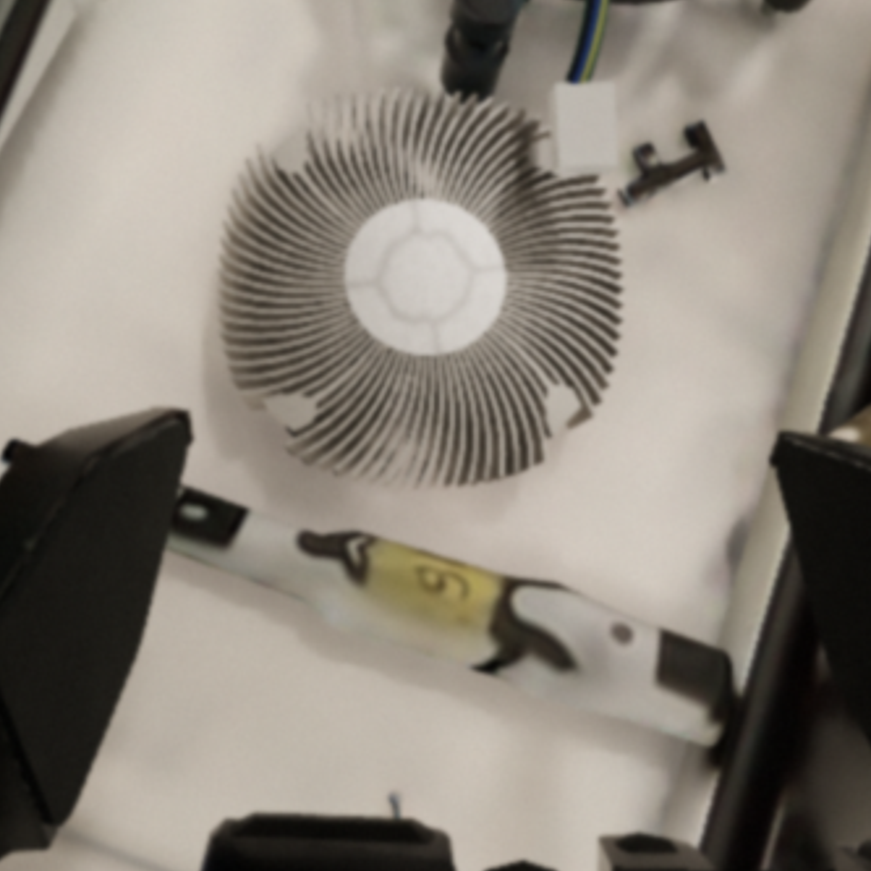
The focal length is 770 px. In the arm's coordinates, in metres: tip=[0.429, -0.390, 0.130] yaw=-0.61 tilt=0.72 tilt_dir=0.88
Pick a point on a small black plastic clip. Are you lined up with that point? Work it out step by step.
Small black plastic clip: pixel (707, 158)
Where the gripper would land if lowered vertically: (444, 473)
Gap right in the picture ≈ 0.060 m
Gap up in the picture ≈ 0.078 m
Picture right, in the arm's axes = (cos(yaw), sin(yaw)) = (cos(-0.61), sin(-0.61)) = (0.820, -0.573)
Picture up, in the arm's axes = (-sin(yaw), cos(yaw)) = (0.573, 0.820)
Move = gap right × picture right + gap up × picture up = 0.060 × (0.820, -0.573) + 0.078 × (0.573, 0.820) = (0.094, 0.030) m
Goal = tip + move = (0.429, -0.390) + (0.094, 0.030) = (0.523, -0.360) m
Distance to move = √(0.094² + 0.030²) = 0.099 m
Lined up (within 0.02 m)? 0.099 ≥ 0.02, so no
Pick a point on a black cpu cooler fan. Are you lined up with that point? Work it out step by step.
Black cpu cooler fan: pixel (472, 58)
Where the gripper would land if lowered vertically: (444, 473)
Gap right in the picture ≈ 0.001 m
Gap up in the picture ≈ 0.086 m
Picture right, in the arm's axes = (cos(yaw), sin(yaw)) = (cos(-0.61), sin(-0.61)) = (0.820, -0.573)
Picture up, in the arm's axes = (-sin(yaw), cos(yaw)) = (0.573, 0.820)
Move = gap right × picture right + gap up × picture up = 0.001 × (0.820, -0.573) + 0.086 × (0.573, 0.820) = (0.050, 0.070) m
Goal = tip + move = (0.429, -0.390) + (0.050, 0.070) = (0.479, -0.320) m
Distance to move = √(0.050² + 0.070²) = 0.086 m
Lined up (within 0.02 m)? 0.086 ≥ 0.02, so no
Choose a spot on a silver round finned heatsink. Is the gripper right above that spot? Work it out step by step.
Silver round finned heatsink: pixel (328, 255)
Where the gripper would land if lowered vertically: (444, 473)
Gap right in the picture ≈ -0.027 m
Gap up in the picture ≈ 0.042 m
Picture right, in the arm's axes = (cos(yaw), sin(yaw)) = (cos(-0.61), sin(-0.61)) = (0.820, -0.573)
Picture up, in the arm's axes = (-sin(yaw), cos(yaw)) = (0.573, 0.820)
Move = gap right × picture right + gap up × picture up = -0.027 × (0.820, -0.573) + 0.042 × (0.573, 0.820) = (0.002, 0.050) m
Goal = tip + move = (0.429, -0.390) + (0.002, 0.050) = (0.431, -0.340) m
Distance to move = √(0.002² + 0.050²) = 0.050 m
Lined up (within 0.02 m)? 0.050 ≥ 0.02, so no
